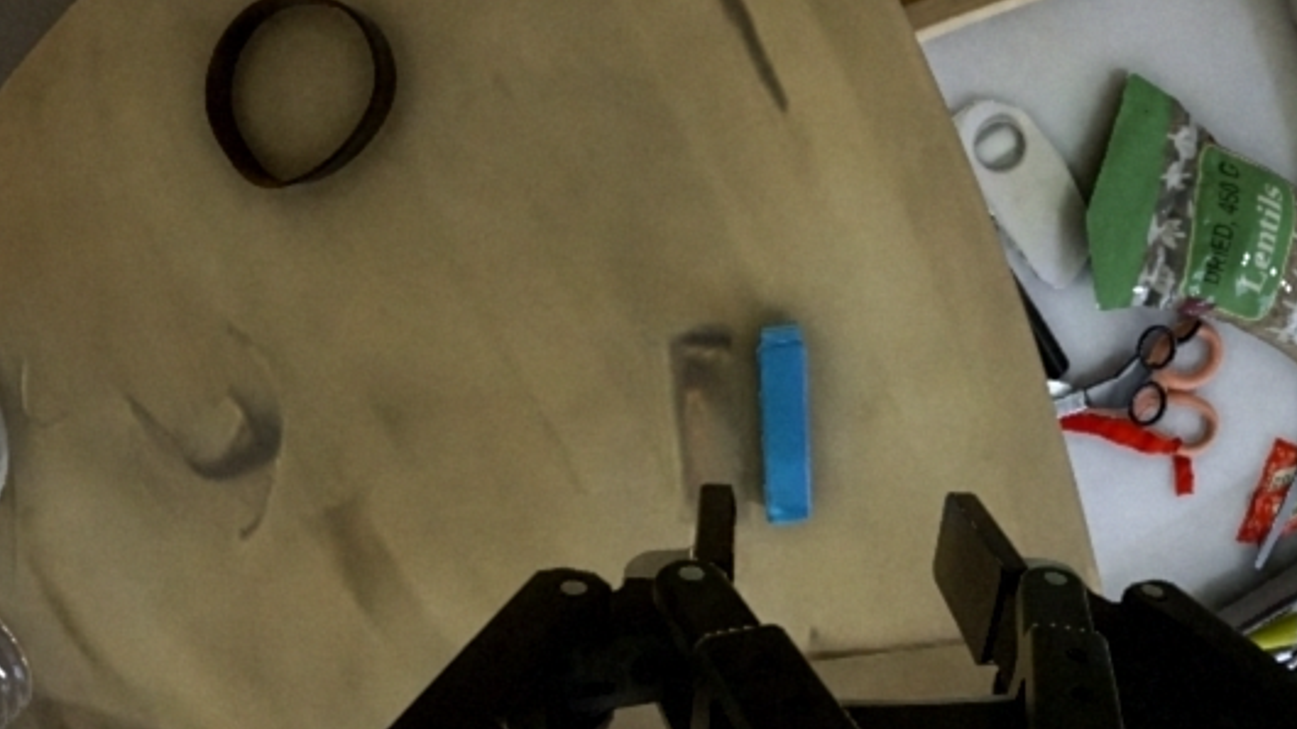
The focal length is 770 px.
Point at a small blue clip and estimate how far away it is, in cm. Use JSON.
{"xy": [784, 466], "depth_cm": 21.1}
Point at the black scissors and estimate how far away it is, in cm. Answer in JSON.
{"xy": [1119, 385], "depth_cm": 39.9}
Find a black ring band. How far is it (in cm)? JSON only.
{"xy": [243, 33], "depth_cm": 17.4}
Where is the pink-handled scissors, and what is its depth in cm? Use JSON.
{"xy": [1117, 434], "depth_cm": 40.9}
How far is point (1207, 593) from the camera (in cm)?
46.4
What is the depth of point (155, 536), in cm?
23.2
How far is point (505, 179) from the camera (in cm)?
19.7
